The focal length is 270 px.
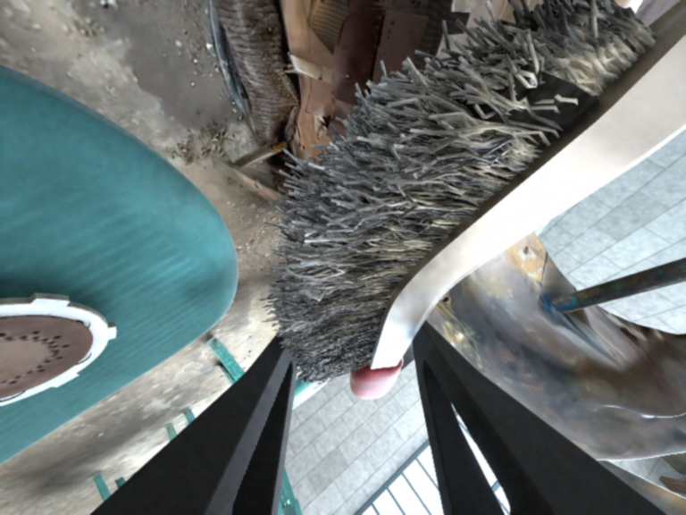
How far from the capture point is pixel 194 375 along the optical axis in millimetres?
1364

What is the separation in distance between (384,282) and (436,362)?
0.04 meters

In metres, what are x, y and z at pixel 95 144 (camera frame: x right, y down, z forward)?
(-0.149, -0.068, 0.161)

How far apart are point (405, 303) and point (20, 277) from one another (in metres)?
0.26

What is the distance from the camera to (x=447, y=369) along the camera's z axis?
0.249 ft

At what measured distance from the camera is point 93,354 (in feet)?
0.76

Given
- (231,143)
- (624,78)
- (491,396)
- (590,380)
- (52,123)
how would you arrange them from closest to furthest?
(624,78)
(491,396)
(52,123)
(590,380)
(231,143)

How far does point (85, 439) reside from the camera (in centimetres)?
114.1

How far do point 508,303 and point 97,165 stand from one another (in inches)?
19.81

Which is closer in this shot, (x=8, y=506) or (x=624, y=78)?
(x=624, y=78)

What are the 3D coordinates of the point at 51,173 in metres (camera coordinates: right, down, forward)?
(-0.165, -0.048, 0.152)

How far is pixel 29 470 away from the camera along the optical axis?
1.04 m

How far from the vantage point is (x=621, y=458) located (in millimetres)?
329

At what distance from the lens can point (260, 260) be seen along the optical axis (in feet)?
3.27

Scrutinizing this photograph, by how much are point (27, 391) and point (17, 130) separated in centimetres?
20.9

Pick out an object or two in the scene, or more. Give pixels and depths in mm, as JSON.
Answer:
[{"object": "metal hub plate", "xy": [87, 316], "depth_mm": 202}, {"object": "red handled wire brush", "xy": [529, 139], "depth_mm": 40}, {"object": "green chair", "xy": [230, 364], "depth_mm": 1167}]

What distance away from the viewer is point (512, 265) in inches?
17.67

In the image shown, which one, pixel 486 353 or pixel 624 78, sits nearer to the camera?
pixel 624 78
